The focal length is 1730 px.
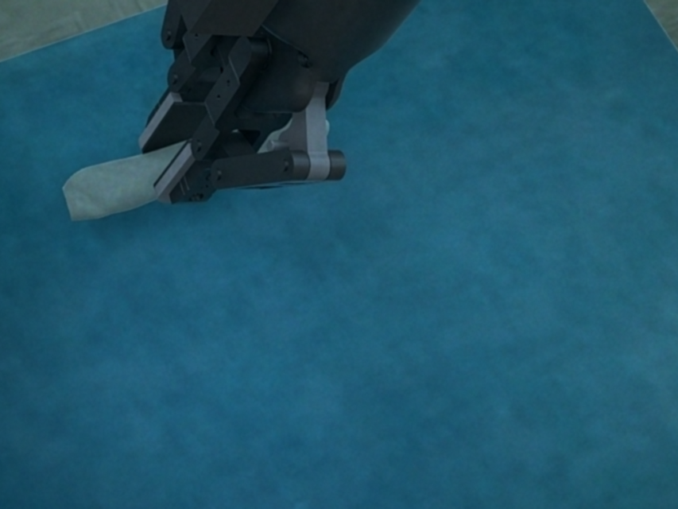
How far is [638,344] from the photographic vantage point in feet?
2.557

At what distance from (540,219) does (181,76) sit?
193 mm

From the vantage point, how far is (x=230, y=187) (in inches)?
26.72

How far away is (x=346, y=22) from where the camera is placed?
0.617 meters

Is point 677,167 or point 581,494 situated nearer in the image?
point 581,494

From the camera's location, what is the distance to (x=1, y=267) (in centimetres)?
76.0

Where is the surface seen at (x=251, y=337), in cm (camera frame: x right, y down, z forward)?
(-3.8, 3.6, 75.9)

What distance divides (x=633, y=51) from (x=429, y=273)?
0.166 metres

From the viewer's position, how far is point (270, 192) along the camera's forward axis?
793mm

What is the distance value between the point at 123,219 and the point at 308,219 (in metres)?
0.083

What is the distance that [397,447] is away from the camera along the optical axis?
0.744 m

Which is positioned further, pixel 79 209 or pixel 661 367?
pixel 661 367

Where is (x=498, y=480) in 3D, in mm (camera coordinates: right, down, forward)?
(69, 97, 742)

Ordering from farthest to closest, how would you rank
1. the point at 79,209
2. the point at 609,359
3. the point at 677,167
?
1. the point at 677,167
2. the point at 609,359
3. the point at 79,209

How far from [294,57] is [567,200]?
21.3cm

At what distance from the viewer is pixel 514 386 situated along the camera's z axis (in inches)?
30.04

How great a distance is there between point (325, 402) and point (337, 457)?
0.083 ft

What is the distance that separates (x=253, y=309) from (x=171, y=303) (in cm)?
3.6

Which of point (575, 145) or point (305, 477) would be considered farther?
point (575, 145)

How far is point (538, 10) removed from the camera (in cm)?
85.7

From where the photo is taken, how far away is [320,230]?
0.787m

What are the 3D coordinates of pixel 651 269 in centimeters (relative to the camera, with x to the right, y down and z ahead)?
(14.4, 0.7, 79.8)

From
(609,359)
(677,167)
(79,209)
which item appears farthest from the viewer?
(677,167)
